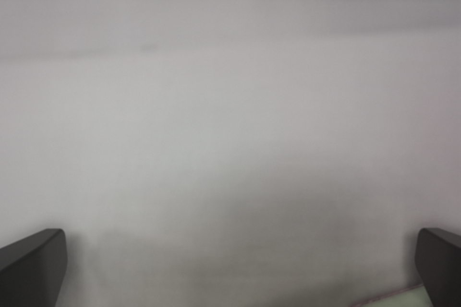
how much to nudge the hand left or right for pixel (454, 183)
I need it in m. That's 0.058 m right.
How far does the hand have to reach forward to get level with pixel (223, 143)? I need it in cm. Approximately 1.8 cm.
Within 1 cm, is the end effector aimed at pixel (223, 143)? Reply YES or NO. NO
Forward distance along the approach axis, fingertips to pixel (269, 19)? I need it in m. Looks like 0.031 m.
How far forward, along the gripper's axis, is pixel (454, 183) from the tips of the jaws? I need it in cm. Still 1.5 cm.
